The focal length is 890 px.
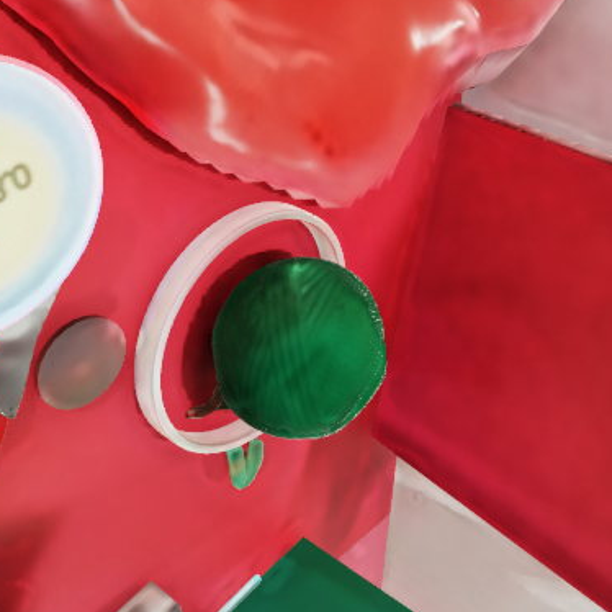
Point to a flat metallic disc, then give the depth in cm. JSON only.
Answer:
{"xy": [82, 351], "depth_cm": 24.5}

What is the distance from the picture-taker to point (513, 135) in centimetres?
31.4

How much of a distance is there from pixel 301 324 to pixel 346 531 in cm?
18.0

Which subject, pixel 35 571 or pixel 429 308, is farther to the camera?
pixel 429 308

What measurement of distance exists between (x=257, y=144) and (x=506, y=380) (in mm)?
150

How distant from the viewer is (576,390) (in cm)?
30.9

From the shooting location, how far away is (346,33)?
0.239m

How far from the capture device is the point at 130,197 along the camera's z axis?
0.784 ft

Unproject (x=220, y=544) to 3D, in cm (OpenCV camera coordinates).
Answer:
(-3.0, 8.6, 33.6)

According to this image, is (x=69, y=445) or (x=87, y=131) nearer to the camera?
(x=87, y=131)

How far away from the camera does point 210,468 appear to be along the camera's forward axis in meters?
0.313

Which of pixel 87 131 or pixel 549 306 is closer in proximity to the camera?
pixel 87 131

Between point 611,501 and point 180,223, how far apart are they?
0.575ft

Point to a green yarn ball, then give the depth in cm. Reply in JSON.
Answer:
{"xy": [297, 359], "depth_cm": 25.5}

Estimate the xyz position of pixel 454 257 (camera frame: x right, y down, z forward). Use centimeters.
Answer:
(5.8, -1.9, 34.2)

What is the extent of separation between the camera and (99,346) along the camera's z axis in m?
0.249

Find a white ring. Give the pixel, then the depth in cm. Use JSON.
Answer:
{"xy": [198, 259], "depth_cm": 25.6}

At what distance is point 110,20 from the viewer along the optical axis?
0.191 metres

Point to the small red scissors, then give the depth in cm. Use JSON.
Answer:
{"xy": [10, 359], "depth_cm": 22.3}

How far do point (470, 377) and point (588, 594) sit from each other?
8.7cm

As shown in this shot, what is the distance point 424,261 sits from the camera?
35.3 centimetres
